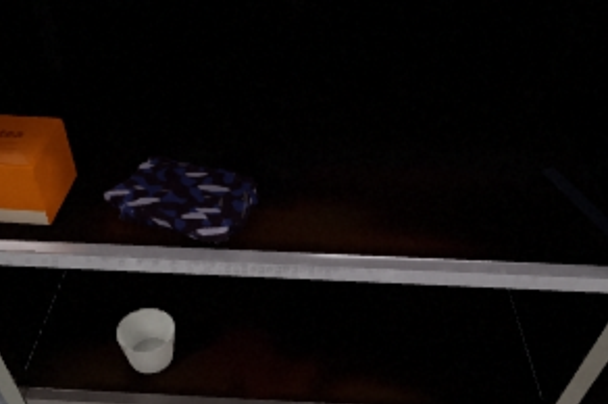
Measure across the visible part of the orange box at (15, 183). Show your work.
Physical size: about 11.7 cm
Edge pixels: (13, 222), (19, 116)
Size in the image = sqrt((19 - 13)^2 + (222 - 116)^2) = 106 px
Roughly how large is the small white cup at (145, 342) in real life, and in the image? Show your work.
Physical size: about 9.4 cm
Edge pixels: (145, 308), (145, 372)
Size in the image = 372 - 308 = 64 px
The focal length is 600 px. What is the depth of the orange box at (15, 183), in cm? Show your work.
Distance = focal length * physical size / size in the image = 600 * 11.7 / 106 = 66.2 cm
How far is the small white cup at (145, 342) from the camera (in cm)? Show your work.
Distance = focal length * physical size / size in the image = 600 * 9.4 / 64 = 88.1 cm
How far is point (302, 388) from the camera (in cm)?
85.1
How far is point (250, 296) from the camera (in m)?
0.97
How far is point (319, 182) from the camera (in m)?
0.72
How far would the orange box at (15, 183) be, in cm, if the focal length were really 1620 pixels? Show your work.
Distance = focal length * physical size / size in the image = 1620 * 11.7 / 106 = 178.8 cm
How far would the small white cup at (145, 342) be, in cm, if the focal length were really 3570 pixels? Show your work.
Distance = focal length * physical size / size in the image = 3570 * 9.4 / 64 = 524.3 cm
